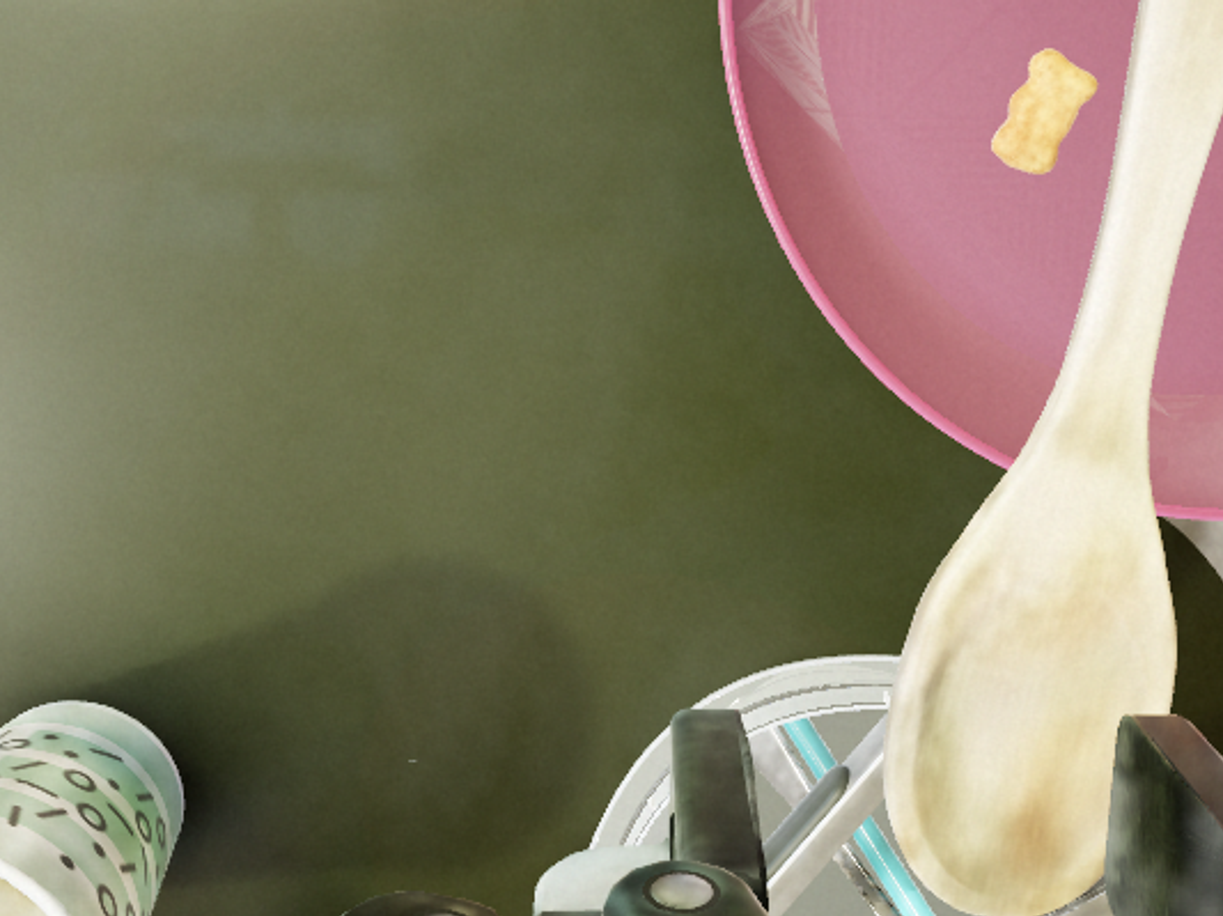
The pale yellow sweet seen at (x=1024, y=150) is approximately 0.011 metres in width.
The span of the pale yellow sweet seen at (x=1024, y=150) along its longest direction is 0.020 metres.
The teal pencil seen at (x=877, y=841) appears at a camera distance of 0.417 metres.
The range from the camera to the pale yellow sweet seen at (x=1024, y=150) is 0.274 metres.
Relative to the camera, the wooden spoon seen at (x=987, y=696) sits at a depth of 0.276 metres.
